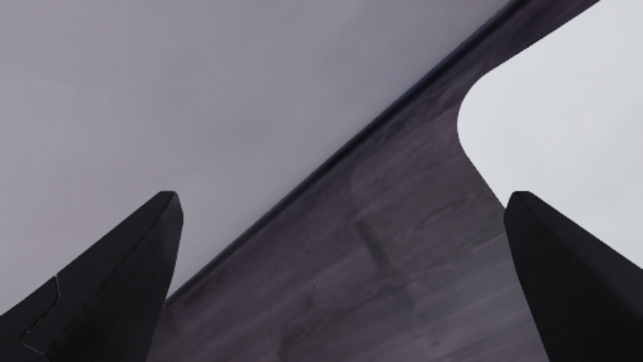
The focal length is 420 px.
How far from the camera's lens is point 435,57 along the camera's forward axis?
99.1 centimetres

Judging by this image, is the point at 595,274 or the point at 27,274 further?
the point at 27,274

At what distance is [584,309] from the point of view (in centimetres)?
8.4

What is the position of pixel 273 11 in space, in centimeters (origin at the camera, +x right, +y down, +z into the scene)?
(-7.3, -25.5, 64.1)

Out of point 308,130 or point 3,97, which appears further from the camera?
point 308,130

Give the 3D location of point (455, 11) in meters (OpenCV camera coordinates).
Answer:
(0.272, -0.344, 0.864)

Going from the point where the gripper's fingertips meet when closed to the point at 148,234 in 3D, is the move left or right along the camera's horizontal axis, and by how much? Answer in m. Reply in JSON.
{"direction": "left", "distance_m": 0.044}

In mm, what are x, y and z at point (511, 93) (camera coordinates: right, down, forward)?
(156, -72, 348)

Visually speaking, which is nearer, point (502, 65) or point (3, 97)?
point (502, 65)

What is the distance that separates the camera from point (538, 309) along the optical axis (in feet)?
0.325

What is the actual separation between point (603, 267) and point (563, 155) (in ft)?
0.914

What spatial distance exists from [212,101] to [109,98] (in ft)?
0.569

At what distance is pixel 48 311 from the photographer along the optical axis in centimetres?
7.2

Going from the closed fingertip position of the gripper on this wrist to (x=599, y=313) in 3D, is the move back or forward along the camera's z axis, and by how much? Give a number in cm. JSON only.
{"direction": "back", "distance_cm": 3.4}

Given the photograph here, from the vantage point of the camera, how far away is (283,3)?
635 millimetres

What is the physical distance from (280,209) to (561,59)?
1154 millimetres

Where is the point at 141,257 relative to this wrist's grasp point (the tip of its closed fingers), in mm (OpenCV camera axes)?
(-44, 10, -23)

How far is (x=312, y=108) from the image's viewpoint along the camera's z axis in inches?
37.09

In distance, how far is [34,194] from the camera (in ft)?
2.506

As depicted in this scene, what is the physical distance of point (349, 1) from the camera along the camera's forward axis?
0.698 m

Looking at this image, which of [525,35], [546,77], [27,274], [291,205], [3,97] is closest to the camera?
[546,77]

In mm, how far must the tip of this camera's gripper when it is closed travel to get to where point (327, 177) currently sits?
1188

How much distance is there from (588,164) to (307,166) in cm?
92.7

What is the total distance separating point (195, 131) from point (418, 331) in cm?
76.0

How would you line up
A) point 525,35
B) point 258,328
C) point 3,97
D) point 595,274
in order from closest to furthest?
point 595,274, point 3,97, point 525,35, point 258,328

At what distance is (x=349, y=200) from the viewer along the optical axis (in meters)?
1.249

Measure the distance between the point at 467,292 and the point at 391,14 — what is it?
0.671 metres
